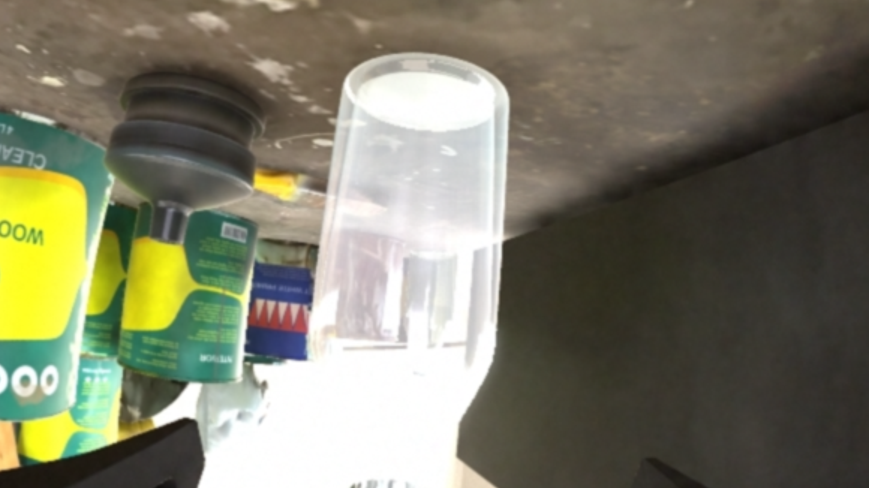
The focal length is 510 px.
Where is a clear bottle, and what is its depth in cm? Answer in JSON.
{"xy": [403, 261], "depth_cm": 15.7}
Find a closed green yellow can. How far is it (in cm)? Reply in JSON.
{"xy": [174, 291], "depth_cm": 51.9}
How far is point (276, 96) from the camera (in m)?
0.245
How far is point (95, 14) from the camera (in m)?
0.165
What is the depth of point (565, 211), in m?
0.429
